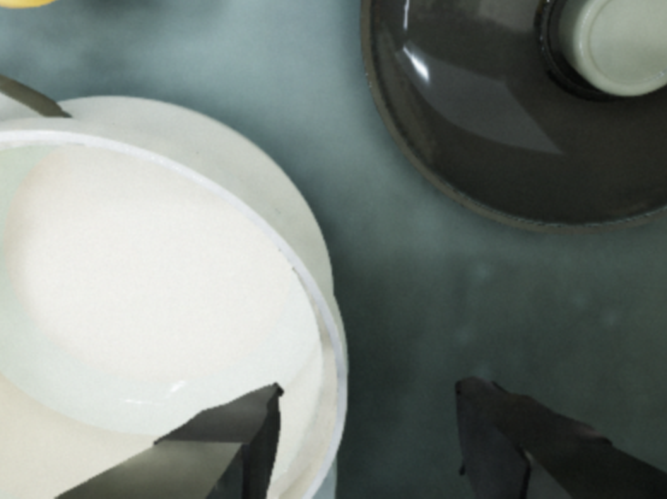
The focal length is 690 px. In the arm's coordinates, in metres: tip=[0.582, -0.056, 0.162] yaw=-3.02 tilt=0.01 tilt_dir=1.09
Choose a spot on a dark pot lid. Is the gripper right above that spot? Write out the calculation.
Dark pot lid: at (493, 48)
Going straight down, the gripper lands at: (364, 237)
Gap right in the picture ≈ 0.030 m
Gap up in the picture ≈ 0.057 m
Picture right, in the arm's axes = (cos(yaw), sin(yaw)) = (cos(-3.02), sin(-3.02)) = (-0.993, -0.121)
Picture up, in the arm's axes = (-sin(yaw), cos(yaw)) = (0.121, -0.993)
Move = gap right · picture right + gap up · picture up = 0.030 · (-0.993, -0.121) + 0.057 · (0.121, -0.993) = (-0.023, -0.060) m
Goal = tip + move = (0.582, -0.056) + (-0.023, -0.060) = (0.559, -0.116) m
Length of the move = √((-0.023)² + (-0.060)²) = 0.064 m
Lined up (within 0.02 m)? 0.064 ≥ 0.02, so no
